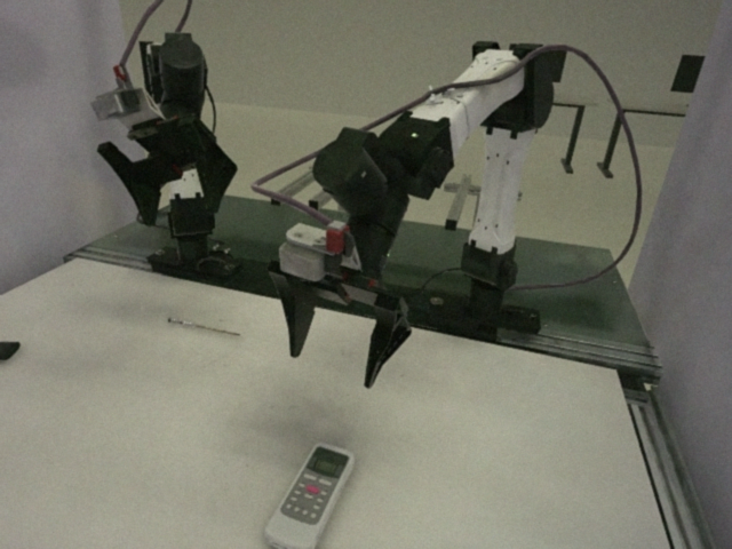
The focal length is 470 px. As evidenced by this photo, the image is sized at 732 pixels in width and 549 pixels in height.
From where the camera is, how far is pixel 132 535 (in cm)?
48.9

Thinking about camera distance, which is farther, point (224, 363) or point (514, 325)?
point (514, 325)

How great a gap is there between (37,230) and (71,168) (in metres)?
0.16

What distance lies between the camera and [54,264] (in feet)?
3.42

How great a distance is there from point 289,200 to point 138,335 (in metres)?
0.52

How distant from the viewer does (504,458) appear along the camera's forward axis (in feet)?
1.99

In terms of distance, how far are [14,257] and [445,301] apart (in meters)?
0.86

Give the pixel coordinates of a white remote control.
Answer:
(324,467)

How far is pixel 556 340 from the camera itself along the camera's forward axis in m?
0.86

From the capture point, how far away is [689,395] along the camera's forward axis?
68.3 centimetres

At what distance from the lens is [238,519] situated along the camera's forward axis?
512 millimetres

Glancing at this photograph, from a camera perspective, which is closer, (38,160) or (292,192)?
(38,160)

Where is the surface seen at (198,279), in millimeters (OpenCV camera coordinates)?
(-353, 11, 996)

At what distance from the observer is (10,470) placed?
55.0 cm

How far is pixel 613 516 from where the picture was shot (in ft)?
1.77

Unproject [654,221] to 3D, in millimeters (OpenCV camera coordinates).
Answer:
(587, -108, 961)

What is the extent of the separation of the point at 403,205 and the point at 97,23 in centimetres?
96.2

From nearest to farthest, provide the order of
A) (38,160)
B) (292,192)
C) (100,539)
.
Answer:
(100,539)
(38,160)
(292,192)
